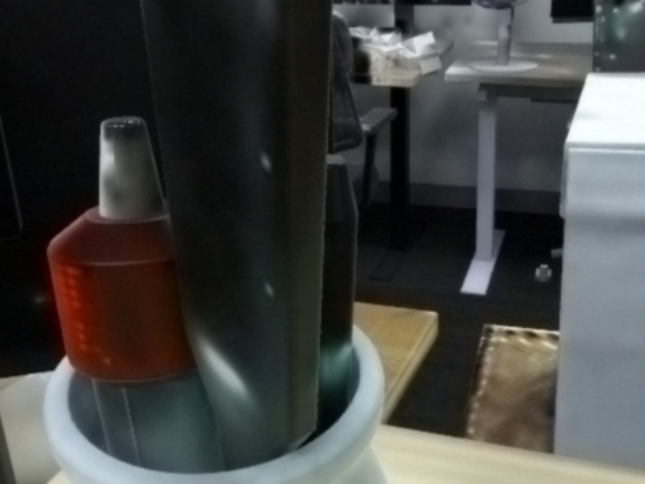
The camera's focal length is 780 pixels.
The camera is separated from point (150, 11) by 8 cm.
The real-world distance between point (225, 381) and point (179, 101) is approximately 4 cm.
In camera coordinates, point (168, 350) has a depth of 11 cm.
